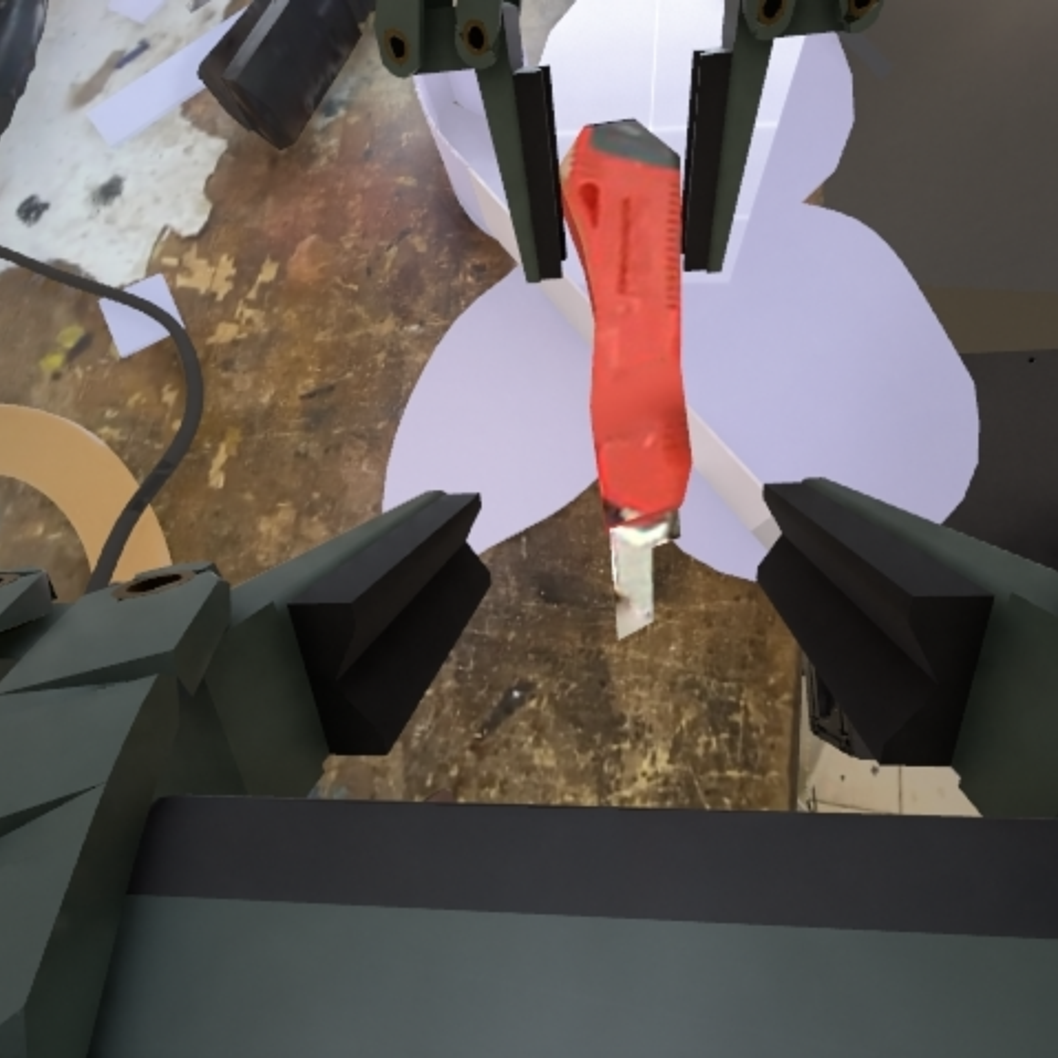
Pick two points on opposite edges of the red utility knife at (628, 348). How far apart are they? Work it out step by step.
Actual span ≈ 17.6 cm
Endpoints: (617, 121), (643, 627)
Span in the image = √((643 - 617)² + (627 - 121)²) = 507 px
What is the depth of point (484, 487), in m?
0.283
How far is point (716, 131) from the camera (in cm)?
12.3
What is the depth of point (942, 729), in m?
0.049
